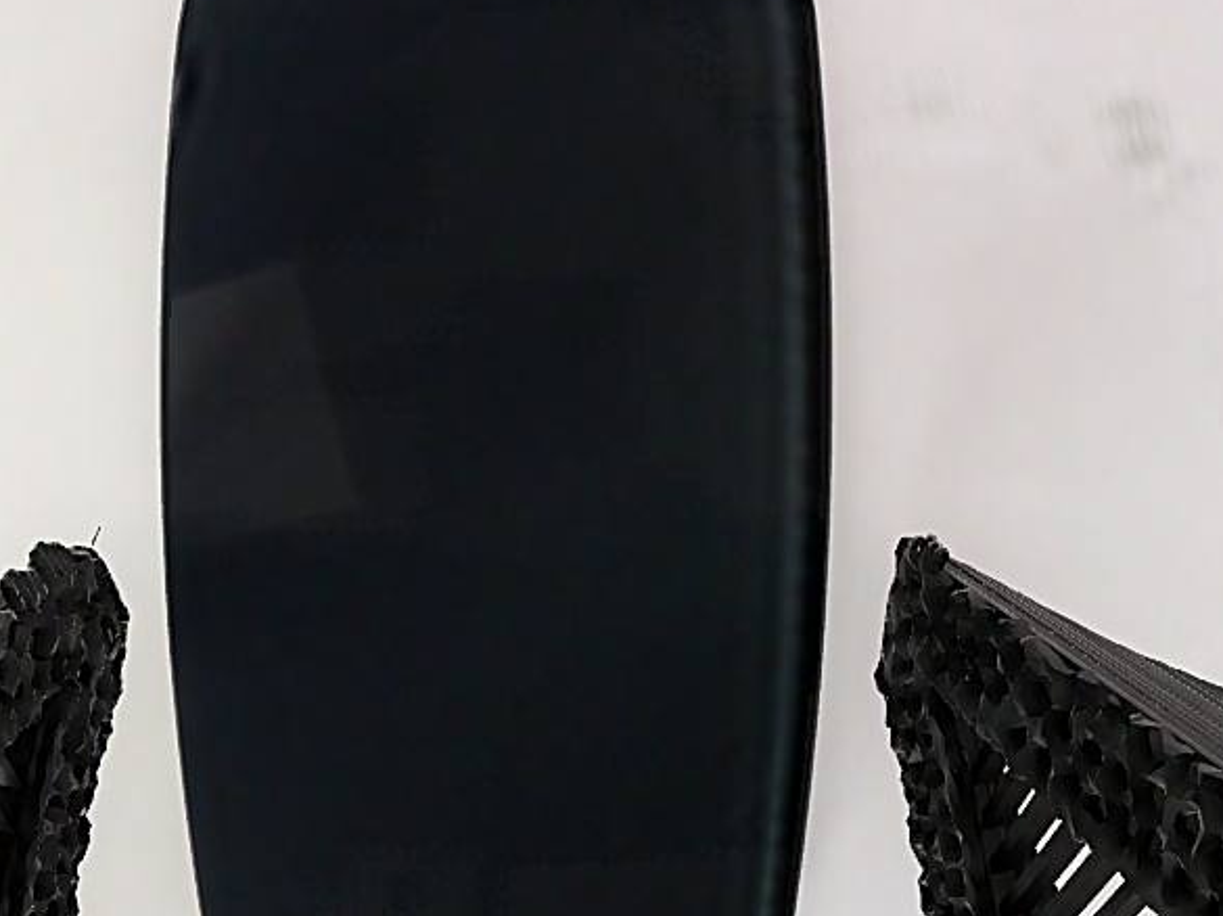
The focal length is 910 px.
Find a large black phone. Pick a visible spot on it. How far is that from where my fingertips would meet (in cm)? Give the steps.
Where the fingertips would meet: pixel (496, 602), depth ~ 9.9 cm
Large black phone: pixel (494, 624), depth ~ 10.0 cm
Forward = object depth - fingertip depth = 10.0 - 9.9 = 0.1 cm
Right of the fingertips ~ 0.0 cm
Down from the fingertips ~ 0.3 cm
Straight-line distance = sqrt(forward**2 + right**2 + down**2) = sqrt(0.1**2 + 0.0**2 + 0.3**2) = 0.3 cm
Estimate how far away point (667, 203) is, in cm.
10.3
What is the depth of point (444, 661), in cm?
10.0
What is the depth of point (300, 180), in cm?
10.2
